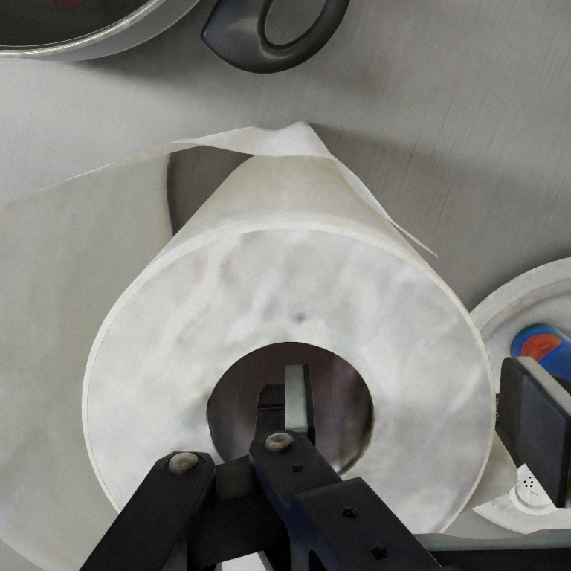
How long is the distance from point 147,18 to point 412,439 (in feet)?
0.82

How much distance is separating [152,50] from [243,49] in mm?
126

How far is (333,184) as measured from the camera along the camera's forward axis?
0.23 meters

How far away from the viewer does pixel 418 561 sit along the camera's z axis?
81 mm

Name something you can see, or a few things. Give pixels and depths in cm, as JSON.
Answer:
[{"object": "black pot", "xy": [230, 32], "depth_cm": 28.8}]

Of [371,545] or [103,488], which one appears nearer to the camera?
[371,545]

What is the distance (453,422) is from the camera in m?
0.15

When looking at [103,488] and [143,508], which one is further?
[103,488]

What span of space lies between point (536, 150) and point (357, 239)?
0.32 meters

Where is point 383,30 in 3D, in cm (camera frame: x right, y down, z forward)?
(6.2, -16.3, 38.4)

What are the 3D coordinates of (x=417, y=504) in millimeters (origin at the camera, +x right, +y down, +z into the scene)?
(34, 57, 157)

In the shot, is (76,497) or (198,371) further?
(76,497)

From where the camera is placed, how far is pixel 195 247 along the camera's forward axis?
138 millimetres

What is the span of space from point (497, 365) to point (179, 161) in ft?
0.90

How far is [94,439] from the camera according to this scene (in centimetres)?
15.2

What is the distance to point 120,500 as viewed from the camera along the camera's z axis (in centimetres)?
15.7

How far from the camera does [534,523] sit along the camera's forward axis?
0.47 m

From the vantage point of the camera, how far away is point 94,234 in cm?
26.2
